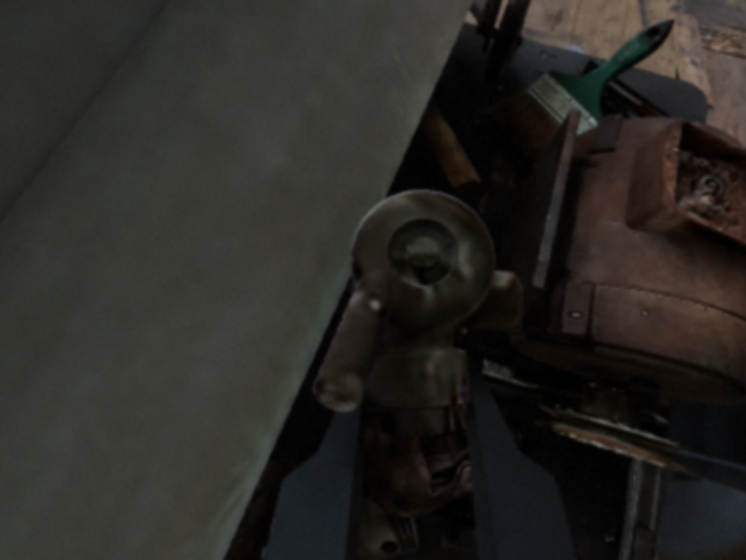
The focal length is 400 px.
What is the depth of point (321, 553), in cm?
6.3
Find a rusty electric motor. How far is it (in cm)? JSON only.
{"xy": [623, 303], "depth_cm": 25.9}
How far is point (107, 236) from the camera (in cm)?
10.9
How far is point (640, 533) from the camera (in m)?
0.353
